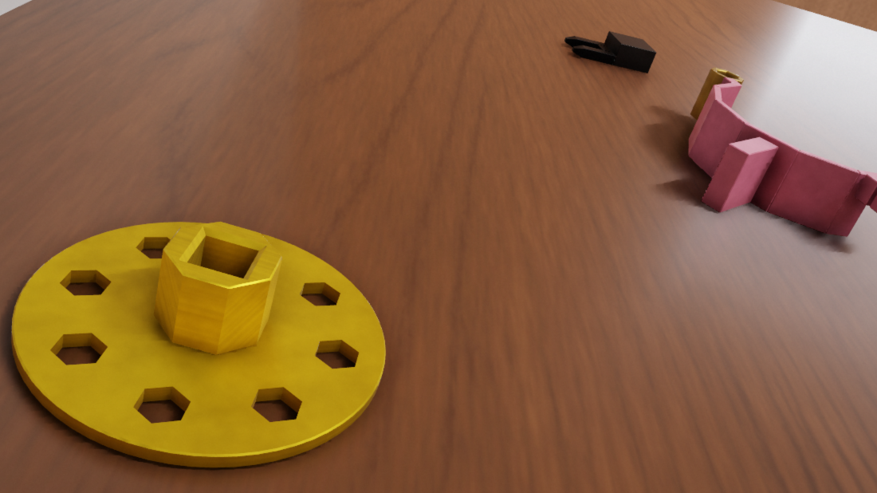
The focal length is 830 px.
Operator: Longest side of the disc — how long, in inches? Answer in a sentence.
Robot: I'd put the disc at 2.6 inches.
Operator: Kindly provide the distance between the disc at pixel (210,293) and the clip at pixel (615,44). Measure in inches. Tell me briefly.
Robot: Estimated: 12.5 inches.
